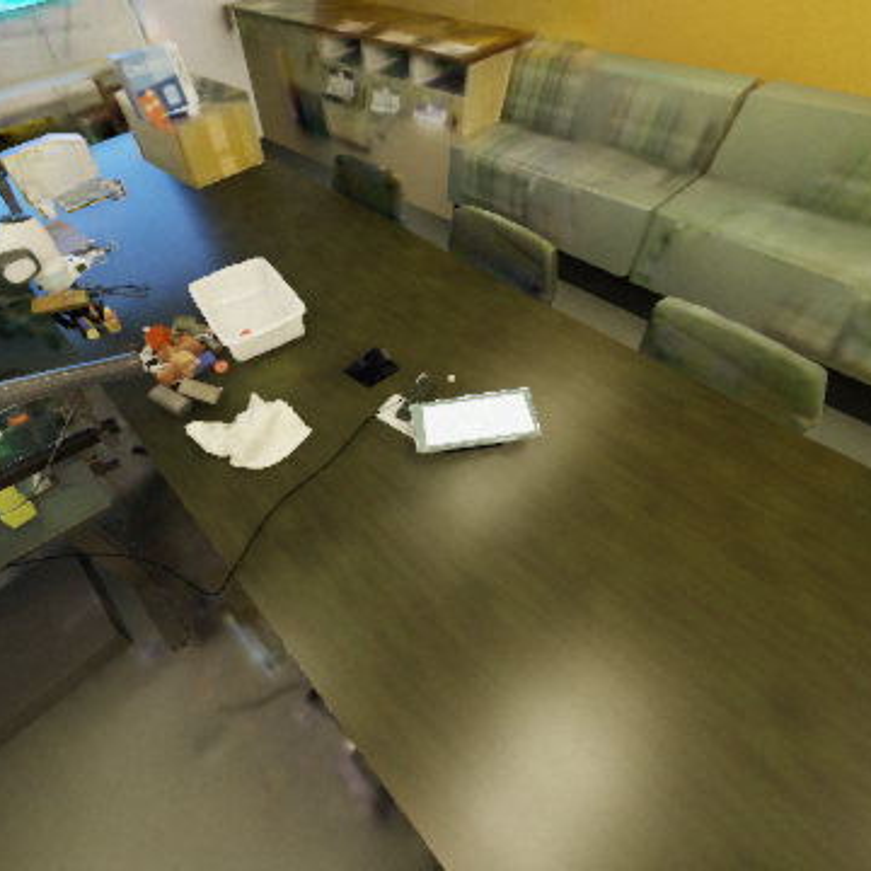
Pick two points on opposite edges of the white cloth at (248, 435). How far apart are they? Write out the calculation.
Real size ≈ 23.3 cm
Opposite edges: (213, 452), (297, 414)
Apparent size = √((297 − 213)² + (452 − 414)²) = 92 px
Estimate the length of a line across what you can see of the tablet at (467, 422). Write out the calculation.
Real size ≈ 29.5 cm
Opposite edges: (414, 431), (534, 413)
Apparent size = √((534 − 414)² + (431 − 413)²) = 121 px
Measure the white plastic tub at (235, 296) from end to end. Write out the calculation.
Real size ≈ 27.2 cm
Opposite edges: (210, 325), (292, 288)
Apparent size = √((292 − 210)² + (325 − 288)²) = 90 px
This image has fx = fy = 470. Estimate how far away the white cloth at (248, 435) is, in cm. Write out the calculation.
Distance = focal length × real size / apparent size = 470 × 23.3 / 92 = 119.0 cm
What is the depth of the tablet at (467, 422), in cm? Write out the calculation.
Distance = focal length × real size / apparent size = 470 × 29.5 / 121 = 114.6 cm
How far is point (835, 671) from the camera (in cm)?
82.6
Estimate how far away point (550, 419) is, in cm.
120.4
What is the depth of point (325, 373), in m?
1.36
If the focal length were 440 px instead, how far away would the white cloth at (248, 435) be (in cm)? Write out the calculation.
Distance = focal length × real size / apparent size = 440 × 23.3 / 92 = 111.4 cm
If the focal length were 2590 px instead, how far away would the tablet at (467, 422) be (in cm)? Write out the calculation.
Distance = focal length × real size / apparent size = 2590 × 29.5 / 121 = 631.4 cm
